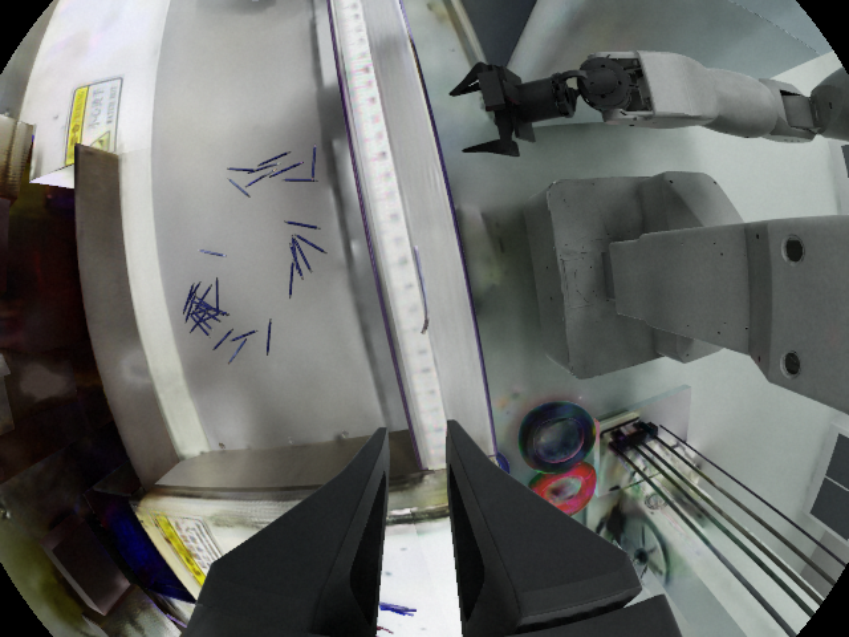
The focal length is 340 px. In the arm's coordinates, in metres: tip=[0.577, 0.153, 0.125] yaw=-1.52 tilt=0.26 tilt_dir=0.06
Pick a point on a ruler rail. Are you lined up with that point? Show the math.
Ruler rail: pixel (399, 214)
Going straight down, the gripper lands at: (417, 391)
Offset right in the image: about -0.008 m
Offset up in the image: about 0.081 m
Image right, in the arm's axes = (cos(yaw), sin(yaw)) = (cos(-1.52), sin(-1.52)) = (0.051, -0.999)
Image up, in the arm's axes = (-sin(yaw), cos(yaw)) = (0.999, 0.051)
Move = offset right * image right + offset up * image up = -0.008 * (0.051, -0.999) + 0.081 * (0.999, 0.051) = (0.081, 0.012) m
Goal = tip + move = (0.577, 0.153) + (0.081, 0.012) = (0.658, 0.165) m
Distance to move = sqrt(0.081^2 + 0.012^2) = 0.082 m
Lined up (within 0.02 m)? 0.082 >= 0.02, so no
